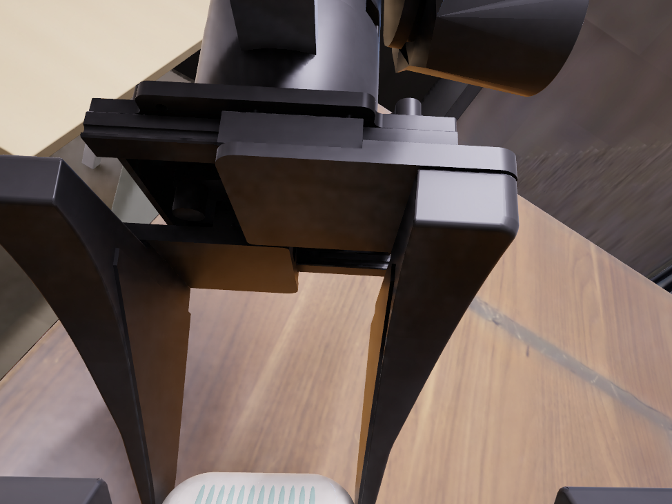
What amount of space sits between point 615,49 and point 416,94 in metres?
0.597

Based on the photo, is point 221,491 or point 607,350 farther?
point 607,350

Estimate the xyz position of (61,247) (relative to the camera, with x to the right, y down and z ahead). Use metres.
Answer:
(-0.059, -0.001, 0.113)

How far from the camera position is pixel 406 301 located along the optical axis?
0.122 meters

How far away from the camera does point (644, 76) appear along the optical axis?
1.579 meters

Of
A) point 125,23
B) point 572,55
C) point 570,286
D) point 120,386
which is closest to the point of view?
point 120,386

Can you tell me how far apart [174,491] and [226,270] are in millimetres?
69

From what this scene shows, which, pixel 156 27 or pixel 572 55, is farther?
pixel 572 55

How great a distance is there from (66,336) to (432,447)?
8.82 inches

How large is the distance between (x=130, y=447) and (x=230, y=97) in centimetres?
10.2

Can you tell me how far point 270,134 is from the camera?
106 millimetres

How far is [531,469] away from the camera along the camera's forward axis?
36.1 centimetres

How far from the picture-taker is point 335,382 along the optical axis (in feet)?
1.090

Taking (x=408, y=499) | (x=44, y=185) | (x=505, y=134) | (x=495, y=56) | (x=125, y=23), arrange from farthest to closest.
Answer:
(x=505, y=134)
(x=125, y=23)
(x=408, y=499)
(x=495, y=56)
(x=44, y=185)

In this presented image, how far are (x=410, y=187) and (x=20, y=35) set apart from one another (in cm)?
86.4

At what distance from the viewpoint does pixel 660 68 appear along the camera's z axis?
1.554 m

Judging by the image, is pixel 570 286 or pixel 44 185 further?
pixel 570 286

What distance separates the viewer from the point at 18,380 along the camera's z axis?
250 millimetres

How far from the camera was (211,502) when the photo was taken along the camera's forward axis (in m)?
0.154

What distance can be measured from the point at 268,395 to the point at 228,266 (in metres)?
0.155

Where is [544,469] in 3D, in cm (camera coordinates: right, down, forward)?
(14.4, 15.1, 36.6)

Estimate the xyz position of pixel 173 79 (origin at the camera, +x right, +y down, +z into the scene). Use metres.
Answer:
(-0.586, -0.622, 1.906)

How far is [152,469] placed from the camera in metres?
0.153
